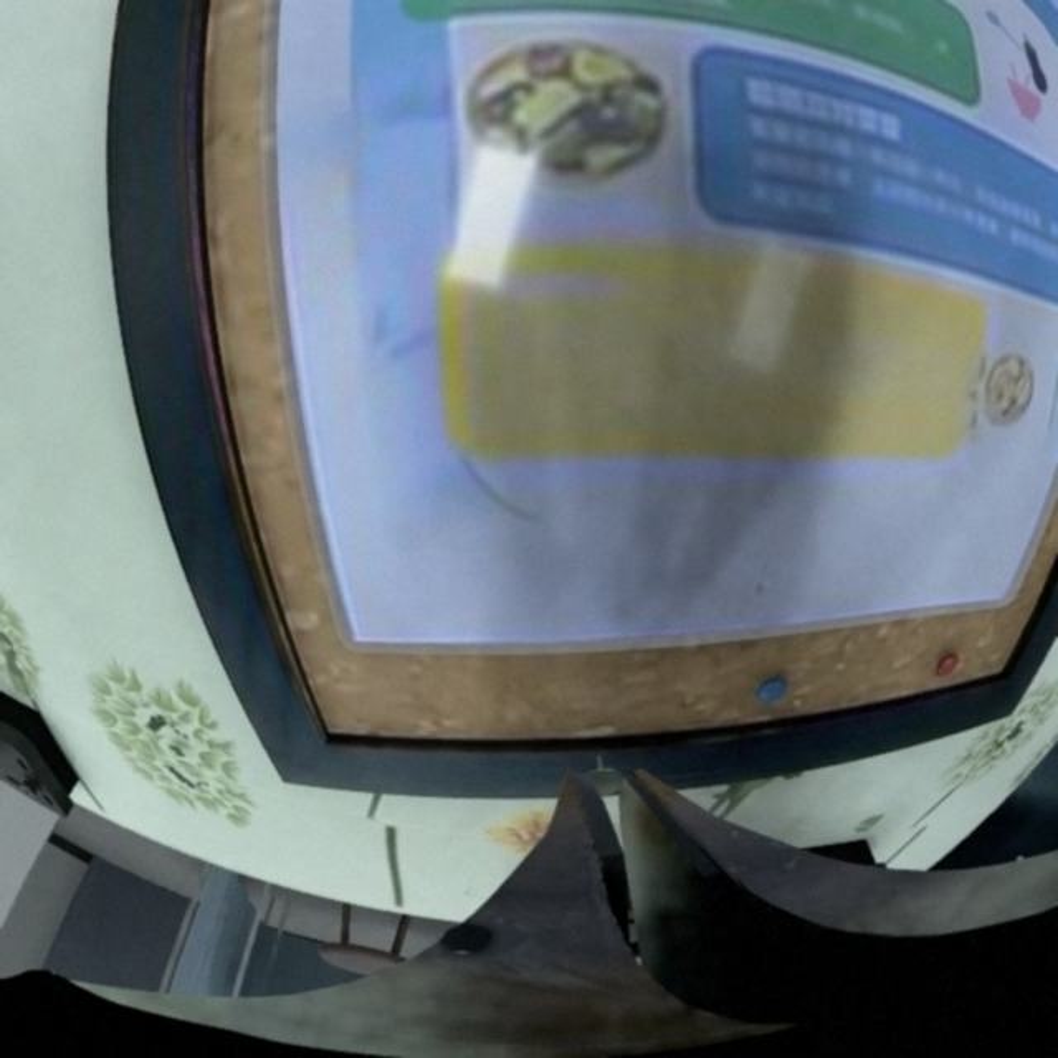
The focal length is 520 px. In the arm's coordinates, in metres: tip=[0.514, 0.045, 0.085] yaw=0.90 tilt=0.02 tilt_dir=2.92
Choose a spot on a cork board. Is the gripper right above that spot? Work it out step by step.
Cork board: pixel (233, 544)
Spot straight below the gripper: (591, 672)
Error right in the picture ≈ -0.085 m
Error up in the picture ≈ 0.040 m
Picture right, in the arm's axes = (cos(yaw), sin(yaw)) = (cos(0.90), sin(0.90)) = (0.622, 0.783)
Picture up, in the arm's axes = (-sin(yaw), cos(yaw)) = (-0.783, 0.622)
Move = error right × picture right + error up × picture up = -0.085 × (0.622, 0.783) + 0.040 × (-0.783, 0.622) = (-0.084, -0.042) m
Goal = tip + move = (0.514, 0.045) + (-0.084, -0.042) = (0.430, 0.003) m
Distance to move = √((-0.084)² + (-0.042)²) = 0.094 m
Lined up (within 0.02 m)? 0.094 ≥ 0.02, so no
